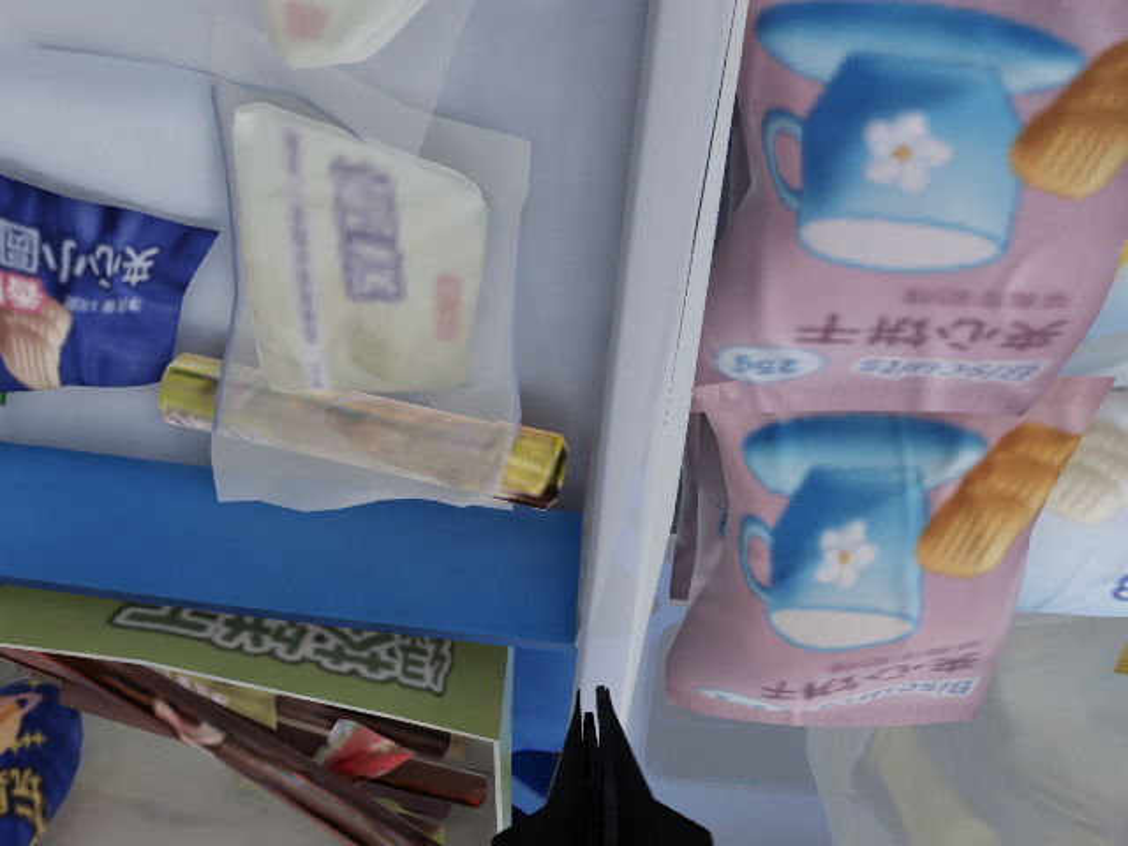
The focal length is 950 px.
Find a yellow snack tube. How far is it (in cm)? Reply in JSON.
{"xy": [526, 467], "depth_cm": 30.3}
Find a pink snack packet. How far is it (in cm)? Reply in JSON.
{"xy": [887, 598], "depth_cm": 20.9}
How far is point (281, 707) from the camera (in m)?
0.356
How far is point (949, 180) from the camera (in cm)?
15.8
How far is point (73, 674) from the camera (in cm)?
34.4
